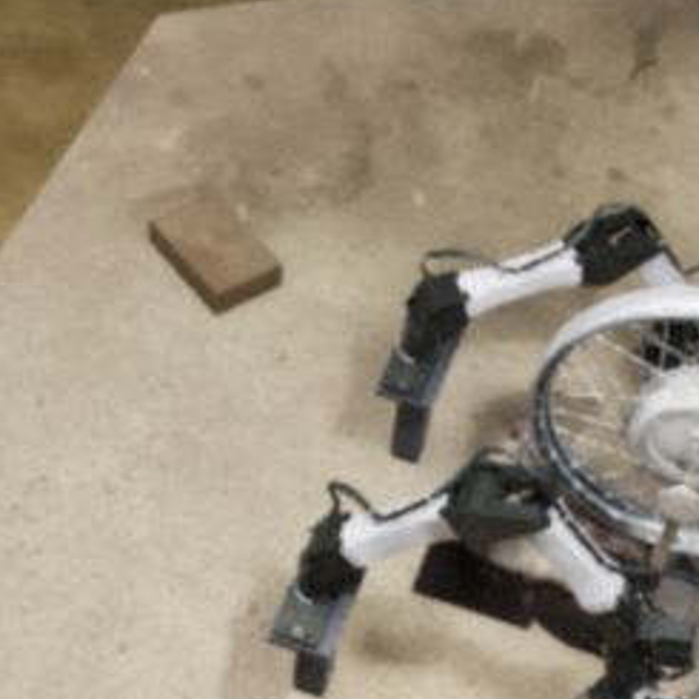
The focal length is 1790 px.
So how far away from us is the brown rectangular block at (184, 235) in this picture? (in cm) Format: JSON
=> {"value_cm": 336}
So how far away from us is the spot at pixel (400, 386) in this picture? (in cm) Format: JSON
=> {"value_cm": 286}
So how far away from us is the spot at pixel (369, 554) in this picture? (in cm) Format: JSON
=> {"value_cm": 246}
